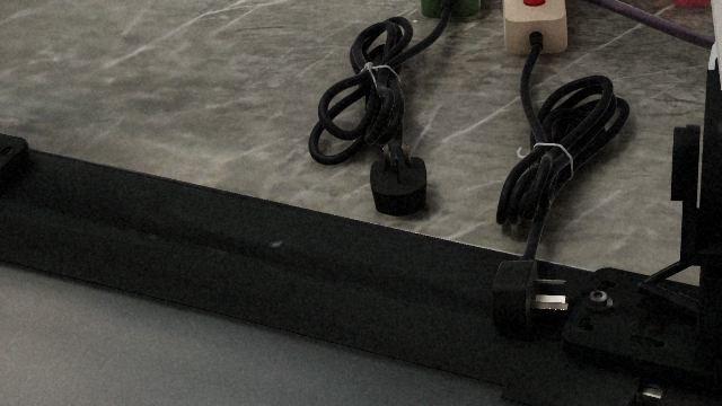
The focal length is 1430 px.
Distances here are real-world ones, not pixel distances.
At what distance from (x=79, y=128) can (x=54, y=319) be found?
0.227 meters

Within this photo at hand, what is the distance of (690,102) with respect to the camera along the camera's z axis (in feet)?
3.278

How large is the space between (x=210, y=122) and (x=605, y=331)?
0.372 metres

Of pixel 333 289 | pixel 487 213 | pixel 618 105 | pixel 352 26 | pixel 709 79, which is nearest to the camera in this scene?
pixel 709 79

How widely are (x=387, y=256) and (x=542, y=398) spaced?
0.159 m

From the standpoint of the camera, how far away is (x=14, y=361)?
32.61 inches

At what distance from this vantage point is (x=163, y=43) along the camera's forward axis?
113.8cm

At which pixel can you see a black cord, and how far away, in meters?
[540,220], 0.873 meters

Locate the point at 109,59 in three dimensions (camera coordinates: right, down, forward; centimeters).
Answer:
(-19.8, -11.4, 112.5)

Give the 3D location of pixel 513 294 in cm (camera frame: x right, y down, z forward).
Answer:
(8.5, 5.1, 79.3)

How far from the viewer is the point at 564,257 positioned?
87.1 centimetres

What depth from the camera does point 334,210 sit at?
3.059ft

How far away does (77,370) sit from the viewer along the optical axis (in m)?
0.817

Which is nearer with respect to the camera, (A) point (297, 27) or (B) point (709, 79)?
(B) point (709, 79)

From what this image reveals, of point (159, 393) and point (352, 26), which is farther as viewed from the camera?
point (352, 26)

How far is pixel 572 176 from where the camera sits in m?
0.924

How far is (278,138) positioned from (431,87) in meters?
0.123

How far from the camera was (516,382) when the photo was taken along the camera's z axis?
0.777 meters
